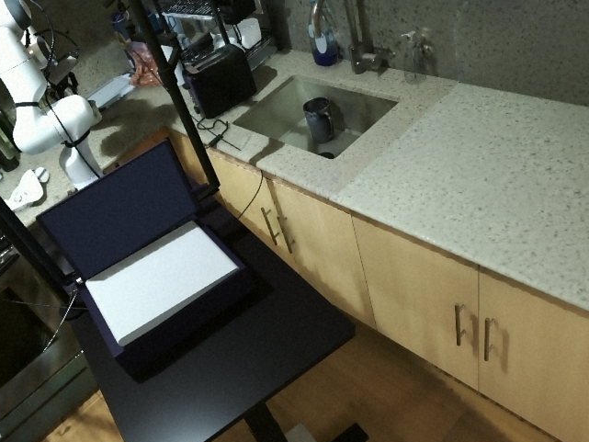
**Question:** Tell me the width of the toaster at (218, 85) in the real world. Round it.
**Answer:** Roughly 0.3m

